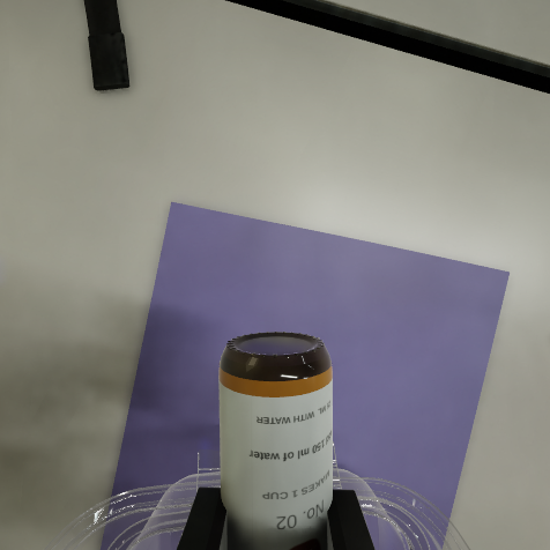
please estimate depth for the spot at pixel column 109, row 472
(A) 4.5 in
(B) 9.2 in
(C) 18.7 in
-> B
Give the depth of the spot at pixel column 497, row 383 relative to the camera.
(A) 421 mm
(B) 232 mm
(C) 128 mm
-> B
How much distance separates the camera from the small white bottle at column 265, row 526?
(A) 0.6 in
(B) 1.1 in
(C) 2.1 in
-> C
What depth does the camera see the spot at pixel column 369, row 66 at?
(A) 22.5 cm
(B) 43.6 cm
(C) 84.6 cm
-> A
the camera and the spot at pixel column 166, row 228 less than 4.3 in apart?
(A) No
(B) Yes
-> A
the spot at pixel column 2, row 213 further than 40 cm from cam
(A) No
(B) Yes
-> A
